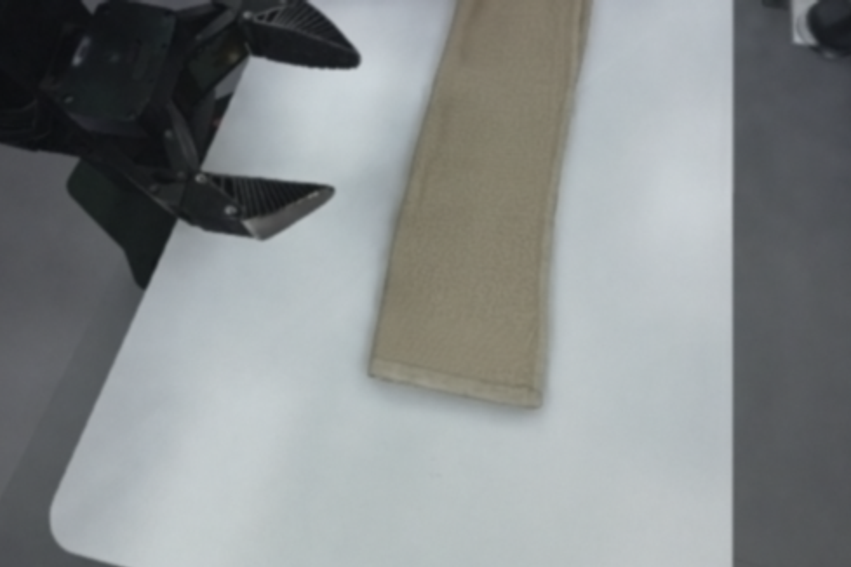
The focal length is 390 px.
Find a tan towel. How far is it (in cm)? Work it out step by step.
Pixel: (455, 320)
Edge pixels: (407, 185), (556, 204)
Size in pixels = √((556 - 407)² + (204 - 185)²) = 150 px
True size ≈ 16.2 cm
Distance = focal length · true size / size in pixels = 390 · 16.2 / 150 = 42.1 cm
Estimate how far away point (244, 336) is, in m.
0.392
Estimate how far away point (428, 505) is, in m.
0.348
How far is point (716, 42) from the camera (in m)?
0.497
